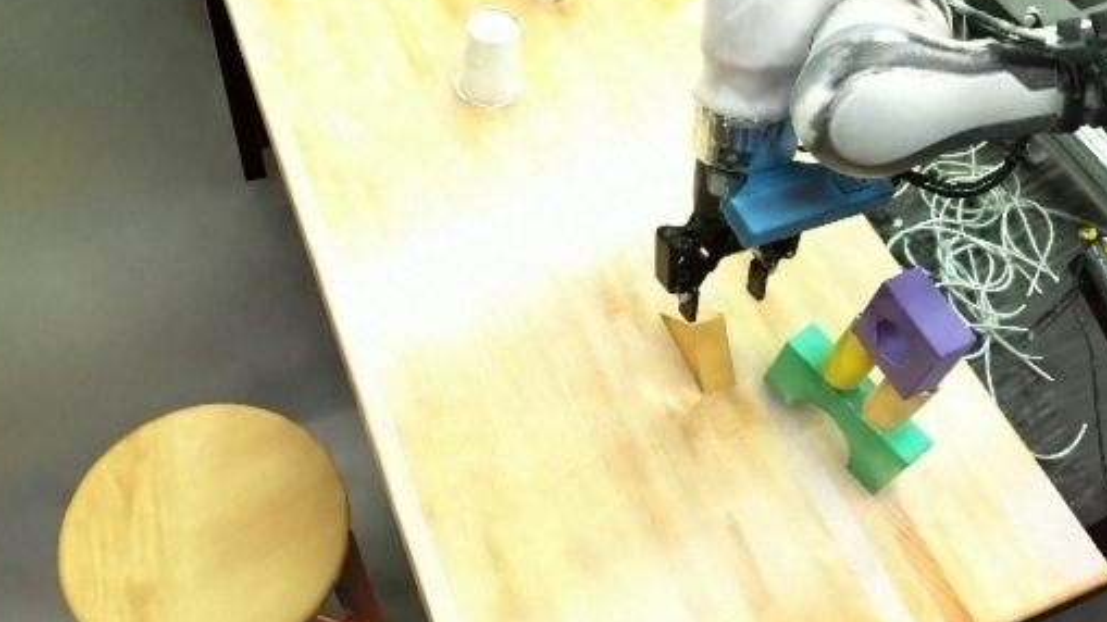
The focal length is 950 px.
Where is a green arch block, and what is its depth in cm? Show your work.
Pixel: (810, 344)
Edge pixels: (783, 348), (904, 469)
Apparent size = √((904 - 783)² + (469 - 348)²) = 171 px
Physical size ≈ 14.9 cm
Depth = focal length × physical size / apparent size = 950 × 14.9 / 171 = 82.8 cm
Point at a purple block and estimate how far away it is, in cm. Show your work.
Pixel: (897, 336)
Edge pixels: (877, 289), (945, 376)
Apparent size = √((945 - 877)² + (376 - 289)²) = 110 px
Physical size ≈ 8.8 cm
Depth = focal length × physical size / apparent size = 950 × 8.8 / 110 = 76.0 cm
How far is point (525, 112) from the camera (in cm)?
110.1
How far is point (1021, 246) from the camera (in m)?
2.32
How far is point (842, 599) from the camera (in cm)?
83.2
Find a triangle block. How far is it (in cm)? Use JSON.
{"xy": [692, 342], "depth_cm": 91.3}
